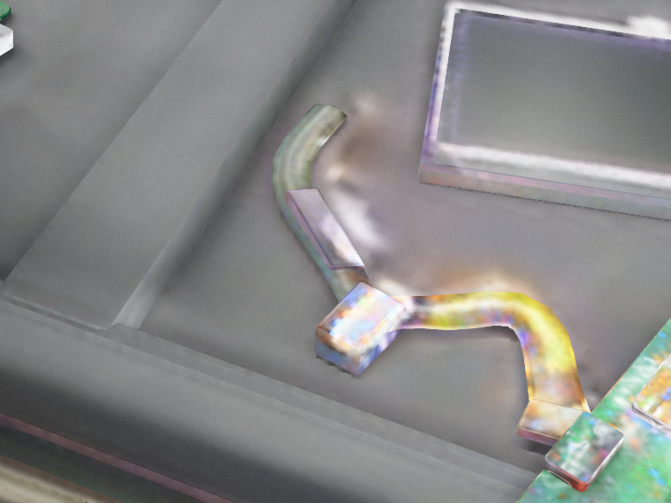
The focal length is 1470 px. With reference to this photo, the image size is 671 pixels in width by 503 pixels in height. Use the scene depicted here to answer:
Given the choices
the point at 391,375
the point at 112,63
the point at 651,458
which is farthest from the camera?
the point at 112,63

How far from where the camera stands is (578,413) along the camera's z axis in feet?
0.748

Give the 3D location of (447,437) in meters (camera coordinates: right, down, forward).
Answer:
(0.018, 0.029, 0.231)

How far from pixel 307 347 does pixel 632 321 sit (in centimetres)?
5.6

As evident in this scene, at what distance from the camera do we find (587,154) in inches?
10.76

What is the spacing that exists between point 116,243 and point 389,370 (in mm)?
49

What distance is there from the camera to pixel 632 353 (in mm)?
245

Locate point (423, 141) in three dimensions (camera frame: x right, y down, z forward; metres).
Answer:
(0.017, -0.021, 0.278)

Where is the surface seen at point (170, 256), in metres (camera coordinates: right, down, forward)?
(-0.027, 0.001, 0.246)

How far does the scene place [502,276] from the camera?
256 millimetres

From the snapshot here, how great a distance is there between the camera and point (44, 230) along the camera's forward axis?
0.800 feet

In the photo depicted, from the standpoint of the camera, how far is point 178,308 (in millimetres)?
245

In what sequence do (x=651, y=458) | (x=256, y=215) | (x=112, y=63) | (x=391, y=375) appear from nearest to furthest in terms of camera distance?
(x=651, y=458)
(x=391, y=375)
(x=256, y=215)
(x=112, y=63)

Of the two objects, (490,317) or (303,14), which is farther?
(303,14)

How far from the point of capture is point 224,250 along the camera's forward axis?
25.5 centimetres

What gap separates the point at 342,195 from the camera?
26.7 cm

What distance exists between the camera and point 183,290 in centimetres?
24.8

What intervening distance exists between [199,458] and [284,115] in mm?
72

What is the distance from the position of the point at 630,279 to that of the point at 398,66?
67mm

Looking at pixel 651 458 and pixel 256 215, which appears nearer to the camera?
pixel 651 458

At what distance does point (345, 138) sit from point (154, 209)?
0.046 metres

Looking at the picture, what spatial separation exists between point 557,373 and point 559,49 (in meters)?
0.085
